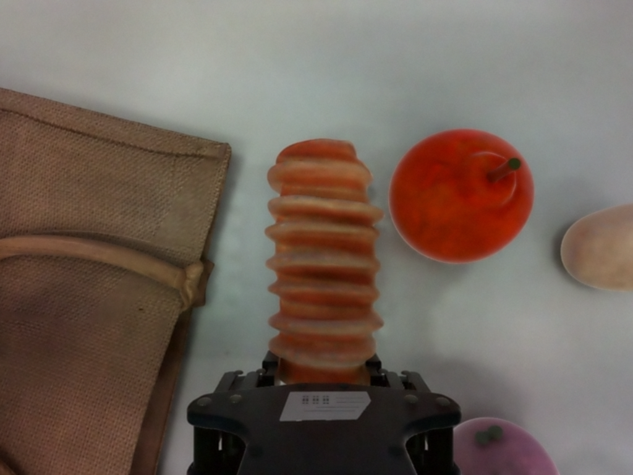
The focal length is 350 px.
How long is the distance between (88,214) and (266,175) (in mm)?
124

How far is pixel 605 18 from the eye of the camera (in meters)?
0.28

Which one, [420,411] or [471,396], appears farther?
[471,396]

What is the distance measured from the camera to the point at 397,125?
26.3cm

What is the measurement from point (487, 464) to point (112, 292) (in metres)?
0.24

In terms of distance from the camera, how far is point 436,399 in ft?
0.39

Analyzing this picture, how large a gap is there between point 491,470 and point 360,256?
0.407ft

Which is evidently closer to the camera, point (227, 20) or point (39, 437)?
point (39, 437)

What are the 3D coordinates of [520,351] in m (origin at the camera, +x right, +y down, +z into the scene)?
(0.140, 0.079, 0.238)

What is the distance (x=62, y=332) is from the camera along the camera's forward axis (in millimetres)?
224

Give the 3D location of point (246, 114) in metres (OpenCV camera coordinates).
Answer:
(-0.053, -0.094, 0.264)

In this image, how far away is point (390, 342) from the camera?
239 mm

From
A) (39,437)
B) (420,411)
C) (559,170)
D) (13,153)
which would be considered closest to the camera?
(420,411)

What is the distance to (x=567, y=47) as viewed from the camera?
0.27 m

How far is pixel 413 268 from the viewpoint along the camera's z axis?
0.809ft

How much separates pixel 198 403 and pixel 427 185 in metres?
0.15

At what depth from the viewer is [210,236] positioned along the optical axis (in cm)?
24.1
